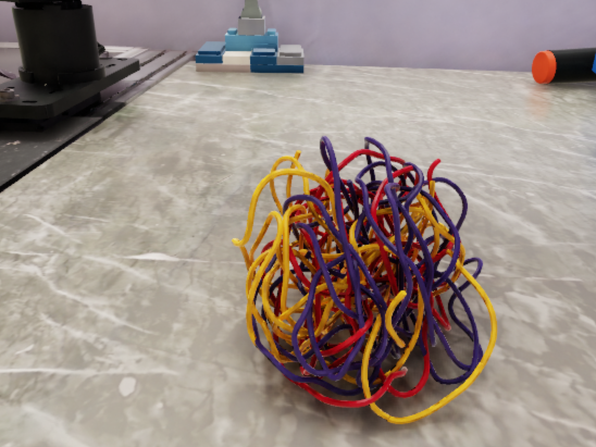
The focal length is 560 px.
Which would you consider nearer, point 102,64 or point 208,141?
point 208,141

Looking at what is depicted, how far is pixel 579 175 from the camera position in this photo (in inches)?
14.64

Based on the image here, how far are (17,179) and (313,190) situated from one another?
24.2 cm

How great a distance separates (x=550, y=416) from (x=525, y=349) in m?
0.033

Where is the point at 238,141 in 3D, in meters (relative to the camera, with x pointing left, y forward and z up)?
(0.046, 0.428, 0.063)

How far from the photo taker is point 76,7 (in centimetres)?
46.4

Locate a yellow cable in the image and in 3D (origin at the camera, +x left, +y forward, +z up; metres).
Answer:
(267, 253), at (0.010, 0.182, -0.010)

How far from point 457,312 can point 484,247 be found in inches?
2.49

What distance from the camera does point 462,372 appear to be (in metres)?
0.197

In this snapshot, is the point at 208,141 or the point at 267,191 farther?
the point at 208,141

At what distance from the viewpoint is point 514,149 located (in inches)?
16.53

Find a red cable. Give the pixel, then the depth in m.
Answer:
[396, 375], 0.180 m

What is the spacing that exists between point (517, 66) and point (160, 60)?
1.551 ft

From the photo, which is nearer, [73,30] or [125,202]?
[125,202]

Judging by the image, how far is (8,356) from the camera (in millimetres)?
204

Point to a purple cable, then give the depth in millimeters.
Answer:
(347, 363), 169 millimeters

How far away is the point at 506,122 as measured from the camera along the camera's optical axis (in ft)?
1.598

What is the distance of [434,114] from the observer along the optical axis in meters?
0.506

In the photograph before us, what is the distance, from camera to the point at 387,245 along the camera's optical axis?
17.4cm

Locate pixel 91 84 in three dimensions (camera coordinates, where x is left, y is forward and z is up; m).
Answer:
(0.174, 0.473, 0.118)
